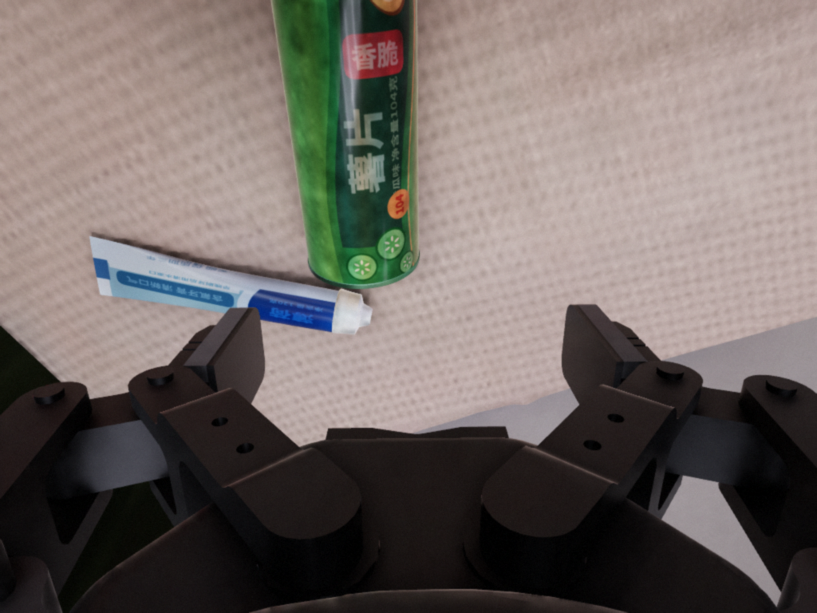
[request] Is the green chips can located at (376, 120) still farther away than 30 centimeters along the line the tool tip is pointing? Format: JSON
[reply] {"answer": false}
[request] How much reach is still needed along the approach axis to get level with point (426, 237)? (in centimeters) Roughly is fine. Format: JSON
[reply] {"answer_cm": 21}
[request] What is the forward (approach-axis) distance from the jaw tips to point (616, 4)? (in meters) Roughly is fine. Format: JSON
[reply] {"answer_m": 0.18}
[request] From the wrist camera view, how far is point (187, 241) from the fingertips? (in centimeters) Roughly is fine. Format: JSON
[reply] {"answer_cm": 26}
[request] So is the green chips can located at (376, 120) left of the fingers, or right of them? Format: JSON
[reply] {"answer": "left"}
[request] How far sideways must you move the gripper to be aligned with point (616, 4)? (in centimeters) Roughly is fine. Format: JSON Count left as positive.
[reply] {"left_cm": -11}
